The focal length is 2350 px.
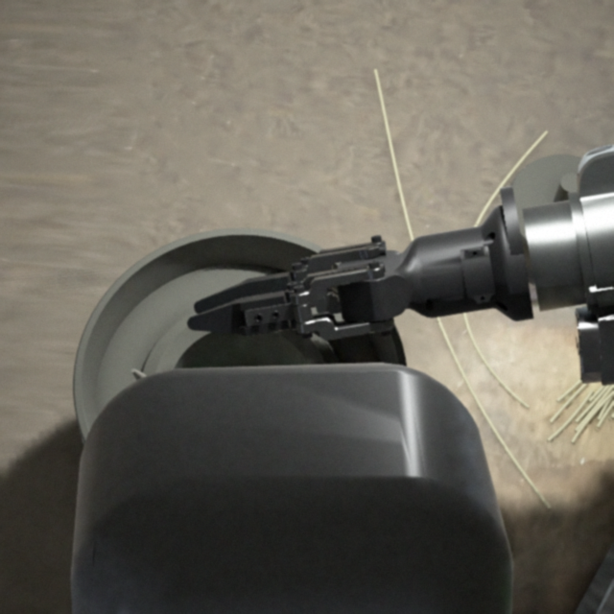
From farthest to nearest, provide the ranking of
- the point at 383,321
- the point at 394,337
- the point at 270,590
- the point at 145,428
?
the point at 394,337 > the point at 383,321 > the point at 145,428 > the point at 270,590

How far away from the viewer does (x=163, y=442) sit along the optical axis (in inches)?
31.54

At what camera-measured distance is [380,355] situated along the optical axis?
146.8 cm

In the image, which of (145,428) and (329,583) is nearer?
(329,583)

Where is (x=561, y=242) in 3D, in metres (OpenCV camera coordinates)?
(0.147, -0.037, 1.353)

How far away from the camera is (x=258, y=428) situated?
2.654ft

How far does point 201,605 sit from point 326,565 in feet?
0.138

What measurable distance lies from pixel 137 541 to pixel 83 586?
0.027m

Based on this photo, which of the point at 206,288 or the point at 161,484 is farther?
the point at 206,288

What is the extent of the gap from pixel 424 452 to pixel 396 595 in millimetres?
59

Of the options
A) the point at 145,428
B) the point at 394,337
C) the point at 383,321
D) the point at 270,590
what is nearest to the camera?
the point at 270,590

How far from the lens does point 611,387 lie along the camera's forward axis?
5.258 feet

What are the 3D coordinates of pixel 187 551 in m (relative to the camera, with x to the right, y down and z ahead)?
(-0.039, 0.079, 0.756)

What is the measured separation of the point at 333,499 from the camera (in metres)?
0.768

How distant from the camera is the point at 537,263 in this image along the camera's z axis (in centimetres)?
135.3

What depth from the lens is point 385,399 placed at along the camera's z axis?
830 millimetres

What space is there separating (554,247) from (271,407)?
555 millimetres

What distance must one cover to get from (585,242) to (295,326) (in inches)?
6.87

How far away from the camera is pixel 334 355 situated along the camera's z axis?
1461mm

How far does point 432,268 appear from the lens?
1.359 meters

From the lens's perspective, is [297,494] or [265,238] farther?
[265,238]

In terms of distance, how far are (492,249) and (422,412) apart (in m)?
0.536

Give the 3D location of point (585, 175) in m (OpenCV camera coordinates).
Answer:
(0.161, -0.076, 1.355)
